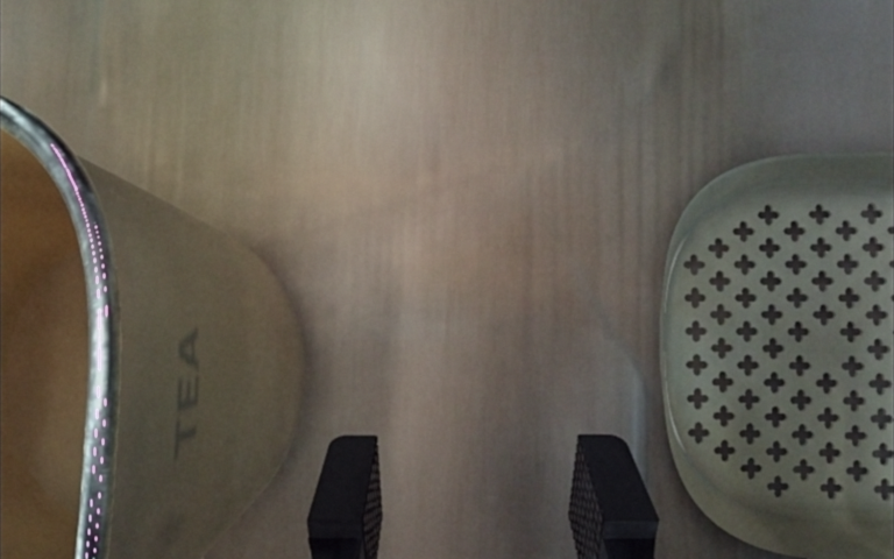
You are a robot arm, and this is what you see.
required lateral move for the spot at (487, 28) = right
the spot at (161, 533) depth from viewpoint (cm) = 13.3
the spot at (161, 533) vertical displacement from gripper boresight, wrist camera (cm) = down: 3.6
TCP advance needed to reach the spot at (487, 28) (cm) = 18.9
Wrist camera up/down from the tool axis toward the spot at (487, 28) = up
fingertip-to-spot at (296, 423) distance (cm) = 14.9
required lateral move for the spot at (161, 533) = left
